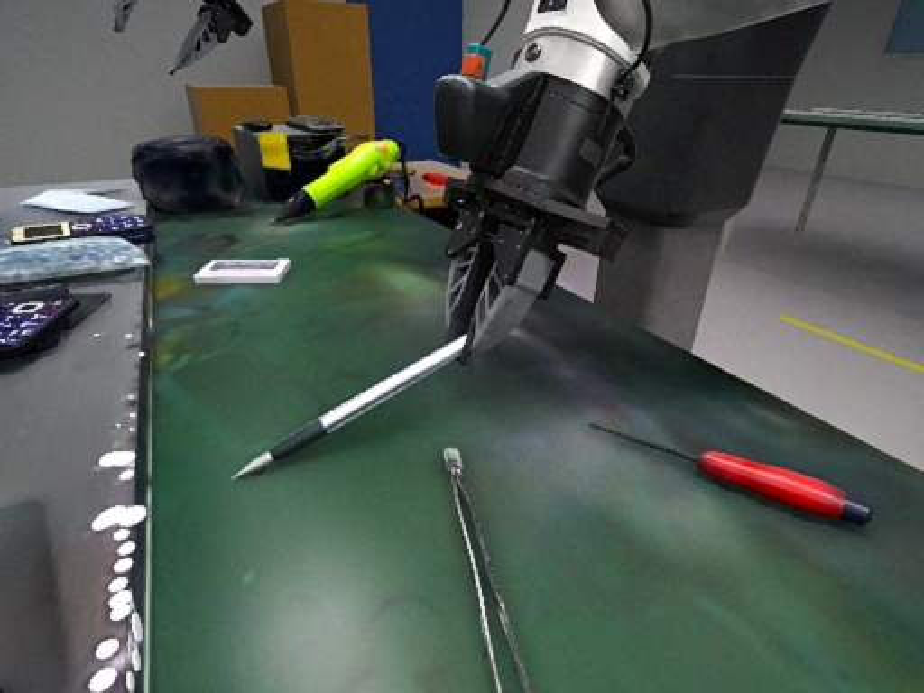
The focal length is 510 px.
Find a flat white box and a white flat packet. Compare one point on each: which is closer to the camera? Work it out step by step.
Flat white box: at (237, 267), depth ≈ 54.2 cm
White flat packet: at (78, 203), depth ≈ 68.4 cm
Comparison: 54.2 < 68.4
Answer: flat white box
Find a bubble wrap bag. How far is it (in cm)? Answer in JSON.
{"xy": [18, 269], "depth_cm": 43.2}
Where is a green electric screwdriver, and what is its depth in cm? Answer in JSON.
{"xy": [332, 183], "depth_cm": 75.2}
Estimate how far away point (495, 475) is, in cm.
28.2
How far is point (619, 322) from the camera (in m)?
0.457
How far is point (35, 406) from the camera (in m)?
0.289
